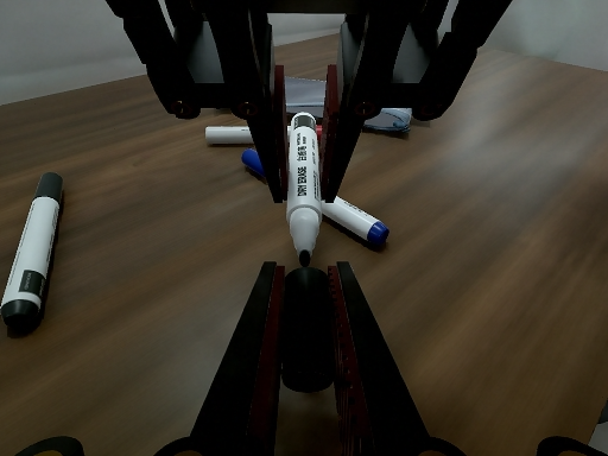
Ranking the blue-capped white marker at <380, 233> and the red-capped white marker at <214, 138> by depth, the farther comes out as the red-capped white marker.
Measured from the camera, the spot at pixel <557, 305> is 20cm away.
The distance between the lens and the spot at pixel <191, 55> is 10cm.
